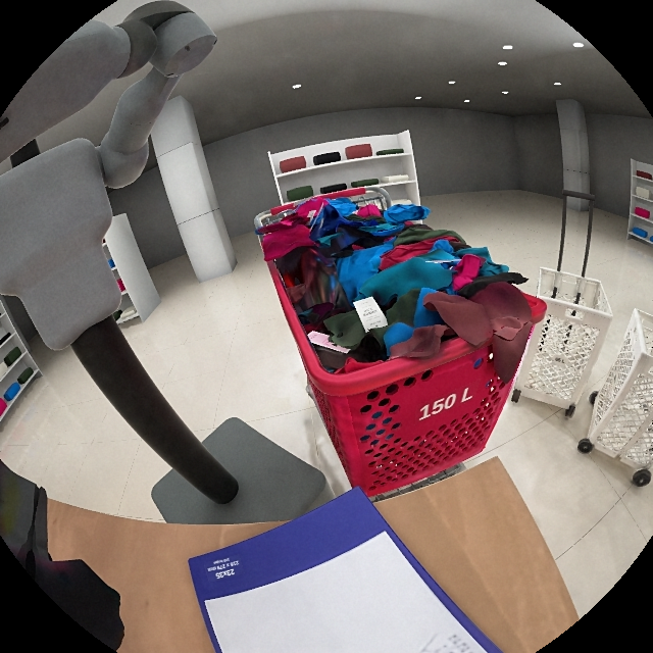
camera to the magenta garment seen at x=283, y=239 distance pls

676 millimeters.

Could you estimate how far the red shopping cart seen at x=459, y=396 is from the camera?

409 millimeters.

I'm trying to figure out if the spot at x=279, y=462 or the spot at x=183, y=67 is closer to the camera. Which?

The spot at x=183, y=67.

